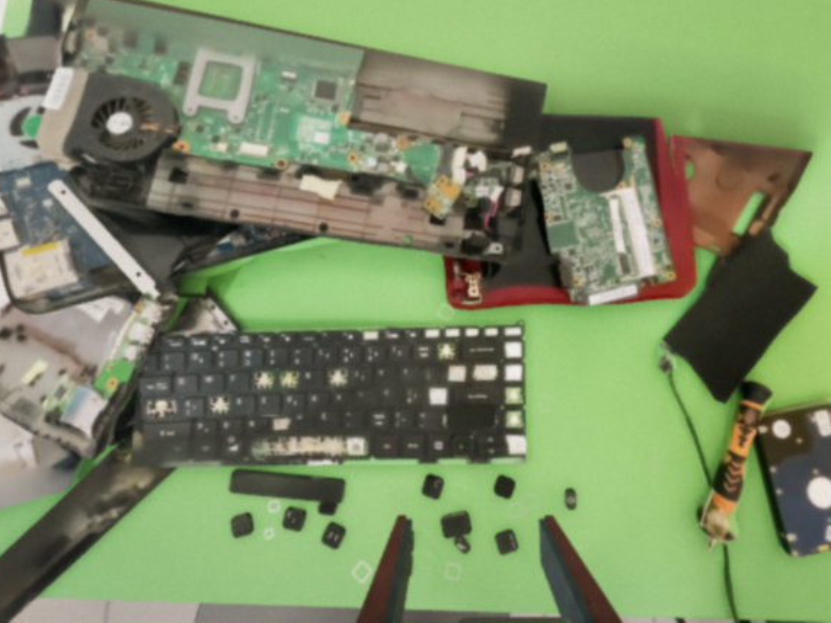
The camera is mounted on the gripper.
- the green motherboard at pixel 334,104 distance to camera (centimeters): 24.5
- breadth of the green board at pixel 604,254 (centimeters): 9.6
- 3D dist the green board at pixel 604,254 to the blue laptop hard drive at pixel 796,483 (centimeters): 23.1
